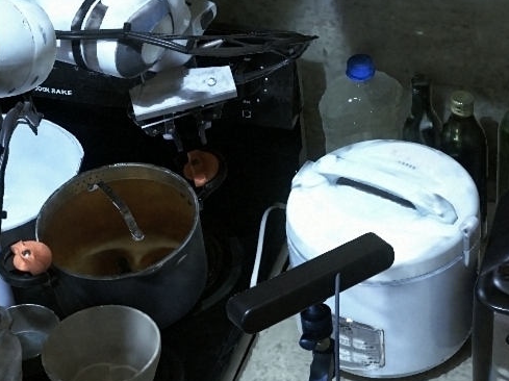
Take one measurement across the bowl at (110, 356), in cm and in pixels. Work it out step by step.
Actual span ≈ 15.4 cm
Opposite edges: (41, 359), (159, 359)
Apparent span = 159 - 41 = 118 px
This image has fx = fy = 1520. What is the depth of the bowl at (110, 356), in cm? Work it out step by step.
Depth = focal length × actual span / apparent span = 1520 × 15.4 / 118 = 198.4 cm
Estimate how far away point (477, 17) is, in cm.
218.5
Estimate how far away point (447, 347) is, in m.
2.094
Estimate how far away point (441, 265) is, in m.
1.984
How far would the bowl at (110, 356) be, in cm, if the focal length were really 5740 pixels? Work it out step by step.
Depth = focal length × actual span / apparent span = 5740 × 15.4 / 118 = 749.1 cm
